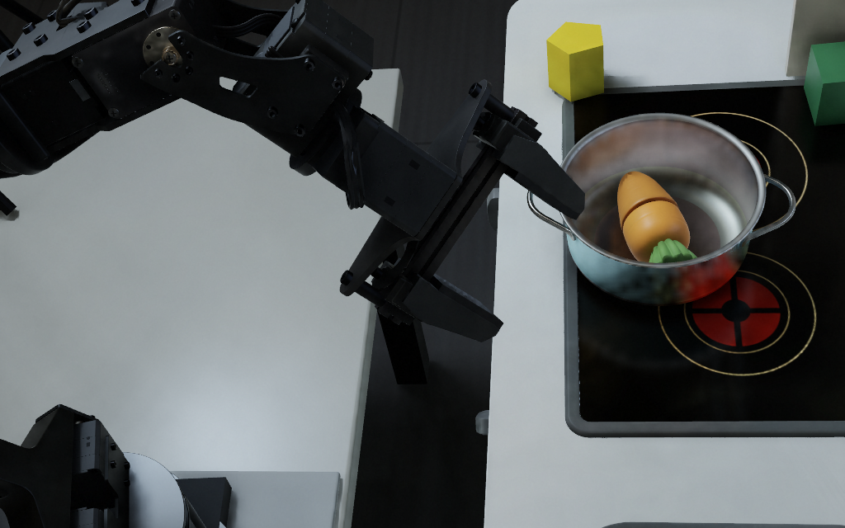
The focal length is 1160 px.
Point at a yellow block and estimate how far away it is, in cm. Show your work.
Position in the image: (569, 40)
Opposite edges: (573, 22), (577, 99)
Size in pixels = sqrt((577 - 573)**2 + (99 - 22)**2) = 77 px
Real size ~ 5.4 cm
Distance = focal length * real size / size in pixels = 1160 * 5.4 / 77 = 81.4 cm
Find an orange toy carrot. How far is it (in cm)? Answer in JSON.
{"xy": [646, 190], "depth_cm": 70.4}
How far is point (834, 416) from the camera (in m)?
0.64
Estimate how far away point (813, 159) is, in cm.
75.2
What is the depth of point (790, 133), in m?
0.77
